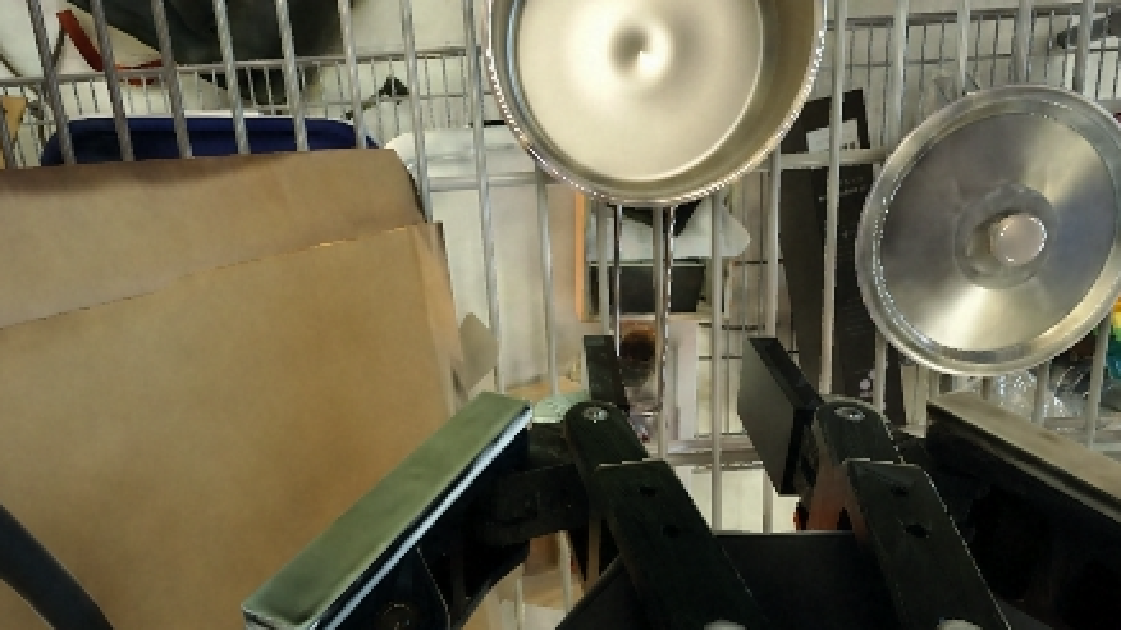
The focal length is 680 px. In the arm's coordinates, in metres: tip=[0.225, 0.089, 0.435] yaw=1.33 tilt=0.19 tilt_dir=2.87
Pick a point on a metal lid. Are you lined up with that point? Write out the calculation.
Metal lid: at (1027, 262)
Going straight down, the gripper lands at: (578, 239)
Offset right in the image ≈ 0.134 m
Offset up in the image ≈ 0.021 m, after correcting for the viewing angle (in raw pixels, the point is below the landing spot)
Image right, in the arm's axes = (cos(yaw), sin(yaw)) = (cos(1.33), sin(1.33)) = (0.238, 0.971)
Image up, in the arm's axes = (-sin(yaw), cos(yaw)) = (-0.971, 0.238)
Move = offset right × image right + offset up × image up = 0.134 × (0.238, 0.971) + 0.021 × (-0.971, 0.238) = (0.012, 0.135) m
Target = tip + move = (0.225, 0.089) + (0.012, 0.135) = (0.237, 0.224) m
Length of the move = √(0.012² + 0.135²) = 0.136 m
Lined up (within 0.02 m)? 0.136 ≥ 0.02, so no
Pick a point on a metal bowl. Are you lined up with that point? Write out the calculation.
Metal bowl: at (666, 49)
Going straight down, the gripper lands at: (578, 239)
Offset right in the image ≈ 0.007 m
Offset up in the image ≈ 0.088 m
Image right, in the arm's axes = (cos(yaw), sin(yaw)) = (cos(1.33), sin(1.33)) = (0.238, 0.971)
Image up, in the arm's axes = (-sin(yaw), cos(yaw)) = (-0.971, 0.238)
Move = offset right × image right + offset up × image up = 0.007 × (0.238, 0.971) + 0.088 × (-0.971, 0.238) = (-0.084, 0.028) m
Target = tip + move = (0.225, 0.089) + (-0.084, 0.028) = (0.141, 0.117) m
Length of the move = √((-0.084)² + 0.028²) = 0.089 m
Lined up (within 0.02 m)? 0.089 ≥ 0.02, so no
